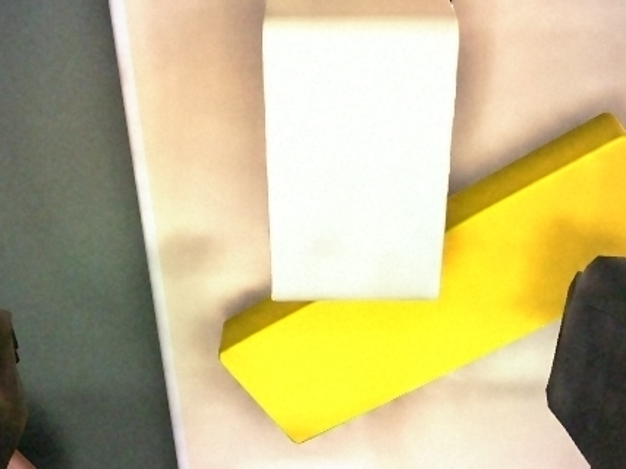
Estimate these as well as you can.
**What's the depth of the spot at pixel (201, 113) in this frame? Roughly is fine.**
5in

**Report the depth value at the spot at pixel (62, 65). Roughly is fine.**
5in

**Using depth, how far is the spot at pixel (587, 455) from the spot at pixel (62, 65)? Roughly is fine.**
4in

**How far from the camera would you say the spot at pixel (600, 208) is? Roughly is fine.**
5in

